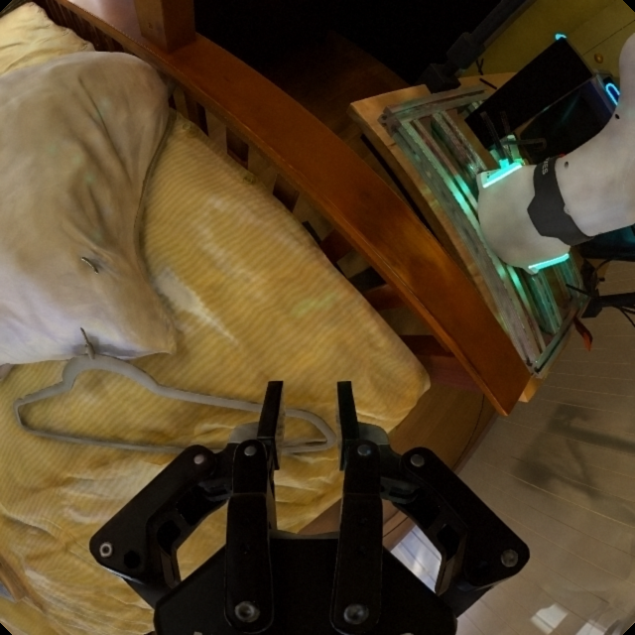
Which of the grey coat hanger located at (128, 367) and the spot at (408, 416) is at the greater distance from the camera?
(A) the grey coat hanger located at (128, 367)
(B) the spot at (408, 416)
B
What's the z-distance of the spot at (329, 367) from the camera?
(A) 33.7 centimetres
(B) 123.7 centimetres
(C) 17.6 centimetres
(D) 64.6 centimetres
A
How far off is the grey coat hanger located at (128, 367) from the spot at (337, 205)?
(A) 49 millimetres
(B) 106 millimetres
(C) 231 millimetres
C
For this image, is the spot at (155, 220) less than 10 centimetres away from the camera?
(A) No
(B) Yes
A
